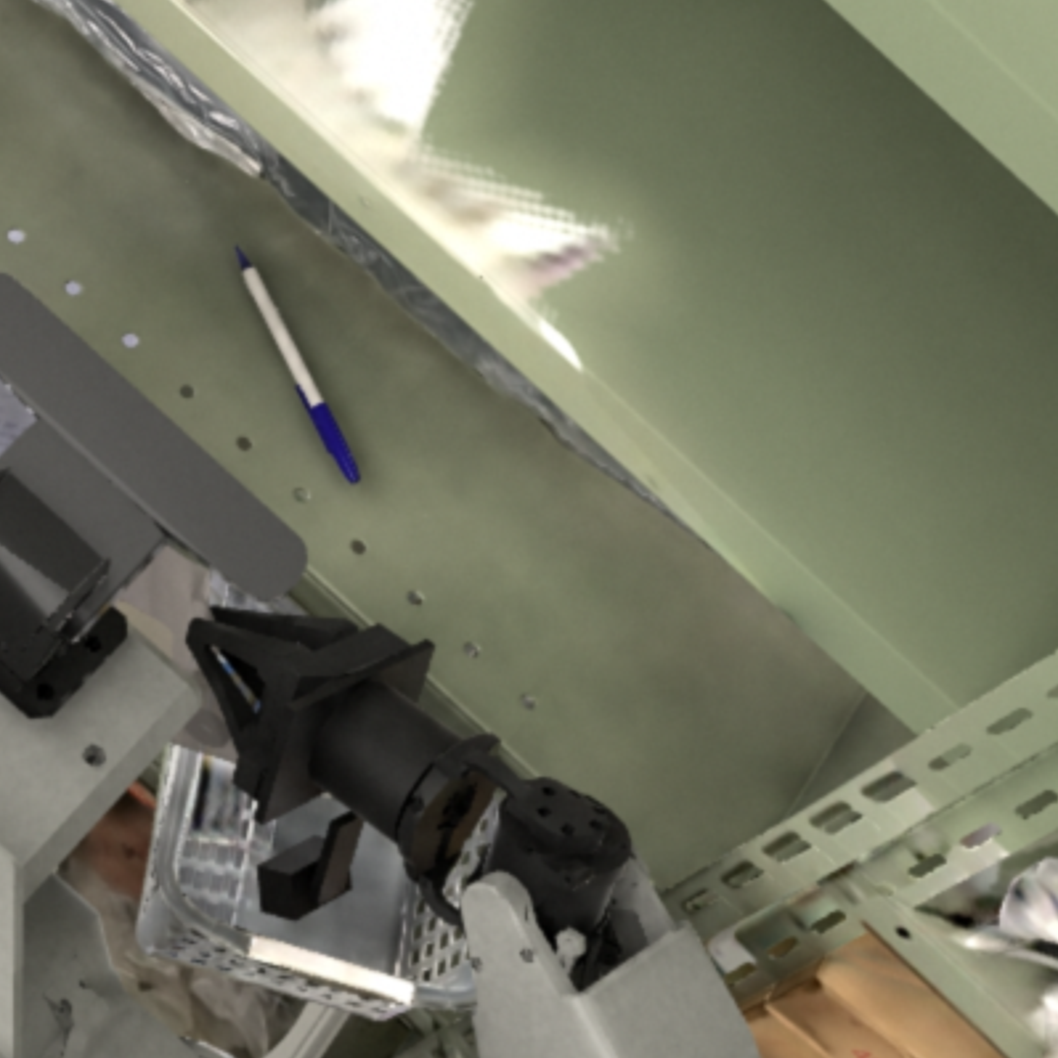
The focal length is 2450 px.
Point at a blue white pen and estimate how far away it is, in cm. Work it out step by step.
Location: (271, 314)
Edge pixels: (236, 252), (356, 482)
Size in the image = √((356 - 236)² + (482 - 252)²) = 259 px
Physical size ≈ 14.5 cm
Distance = focal length × physical size / size in the image = 2450 × 14.5 / 259 = 137.2 cm
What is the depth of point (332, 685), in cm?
111.0
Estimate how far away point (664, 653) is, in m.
1.324
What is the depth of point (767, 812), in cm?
130.3
